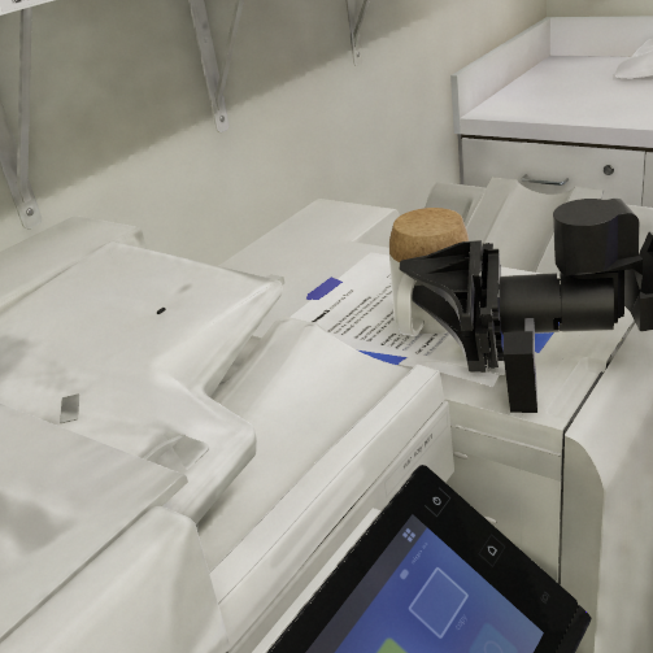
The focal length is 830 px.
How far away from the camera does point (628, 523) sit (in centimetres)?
86.9

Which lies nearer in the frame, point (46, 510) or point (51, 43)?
point (46, 510)

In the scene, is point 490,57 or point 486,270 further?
point 490,57

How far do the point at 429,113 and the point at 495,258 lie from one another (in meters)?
1.201

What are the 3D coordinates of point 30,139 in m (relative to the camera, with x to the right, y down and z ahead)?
(-0.379, -0.239, 1.074)

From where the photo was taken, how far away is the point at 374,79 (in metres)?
1.701

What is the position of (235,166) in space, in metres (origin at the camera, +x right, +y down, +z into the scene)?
(-0.153, -0.269, 1.403)

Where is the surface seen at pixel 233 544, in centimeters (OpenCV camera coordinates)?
(-7.1, 16.7, 62.8)

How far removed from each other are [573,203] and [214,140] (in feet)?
2.452

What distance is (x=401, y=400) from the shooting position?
71.9 centimetres

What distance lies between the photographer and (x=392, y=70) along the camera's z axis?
175.1 cm

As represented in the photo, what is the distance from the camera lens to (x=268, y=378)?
778 millimetres

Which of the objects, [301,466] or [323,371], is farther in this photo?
[323,371]

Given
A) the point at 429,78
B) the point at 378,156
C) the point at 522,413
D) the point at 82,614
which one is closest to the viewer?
the point at 82,614

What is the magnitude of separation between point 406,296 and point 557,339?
168mm

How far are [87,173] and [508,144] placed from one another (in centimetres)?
112.9

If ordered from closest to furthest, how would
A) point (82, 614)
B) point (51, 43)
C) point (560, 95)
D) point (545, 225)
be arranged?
point (82, 614)
point (51, 43)
point (545, 225)
point (560, 95)

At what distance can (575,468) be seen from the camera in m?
0.747

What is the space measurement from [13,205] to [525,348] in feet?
2.297

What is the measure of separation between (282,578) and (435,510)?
0.407 ft

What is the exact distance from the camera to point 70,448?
0.563 meters

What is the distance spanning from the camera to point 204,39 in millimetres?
1286

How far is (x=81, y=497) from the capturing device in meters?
0.517
